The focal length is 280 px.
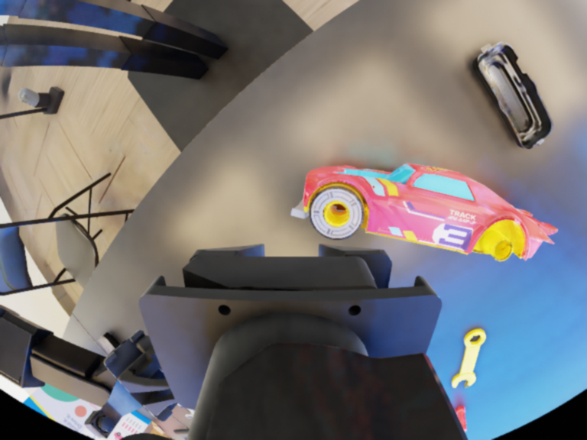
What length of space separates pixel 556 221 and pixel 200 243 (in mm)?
491

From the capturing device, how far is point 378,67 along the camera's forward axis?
0.844 feet

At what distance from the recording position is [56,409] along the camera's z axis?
60.1 cm

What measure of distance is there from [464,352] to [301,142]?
1.266ft

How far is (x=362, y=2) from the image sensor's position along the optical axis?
0.769 ft

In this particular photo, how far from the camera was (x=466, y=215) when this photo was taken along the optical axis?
191 mm

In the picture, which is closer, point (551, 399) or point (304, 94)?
point (304, 94)

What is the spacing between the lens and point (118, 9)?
0.351m

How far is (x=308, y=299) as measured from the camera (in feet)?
0.268

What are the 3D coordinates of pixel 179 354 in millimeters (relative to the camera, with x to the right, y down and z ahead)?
(-42, 49, 89)

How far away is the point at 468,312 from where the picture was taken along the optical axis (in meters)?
0.322

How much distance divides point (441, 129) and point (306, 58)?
16.4 centimetres

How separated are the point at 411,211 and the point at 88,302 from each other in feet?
2.411

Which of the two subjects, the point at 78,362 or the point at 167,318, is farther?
the point at 78,362

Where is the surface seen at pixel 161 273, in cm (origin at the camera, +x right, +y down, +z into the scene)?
(-22.2, 9.0, 43.5)

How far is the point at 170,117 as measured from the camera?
0.899 meters

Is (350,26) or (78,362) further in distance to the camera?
(78,362)
